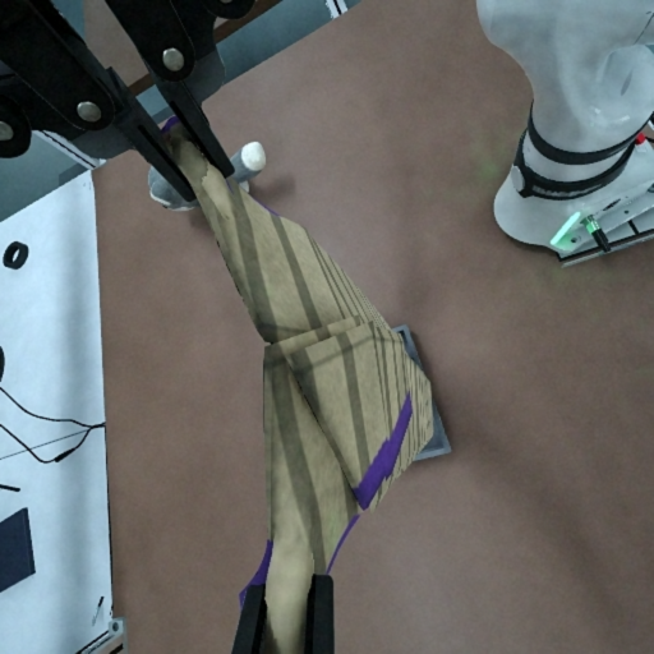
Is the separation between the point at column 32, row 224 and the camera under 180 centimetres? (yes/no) Yes.
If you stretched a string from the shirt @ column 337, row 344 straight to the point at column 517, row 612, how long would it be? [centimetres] ~58.2 centimetres.
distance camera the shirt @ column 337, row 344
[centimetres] ~12.3 centimetres.
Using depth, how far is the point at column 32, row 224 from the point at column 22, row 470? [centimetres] ~75.2 centimetres.
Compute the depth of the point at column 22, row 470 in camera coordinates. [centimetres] ~84.5 centimetres.
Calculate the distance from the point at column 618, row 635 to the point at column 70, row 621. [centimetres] ~98.9 centimetres.
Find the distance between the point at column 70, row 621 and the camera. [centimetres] ~70.4 centimetres.
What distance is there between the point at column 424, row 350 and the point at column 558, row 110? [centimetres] ~36.3 centimetres.
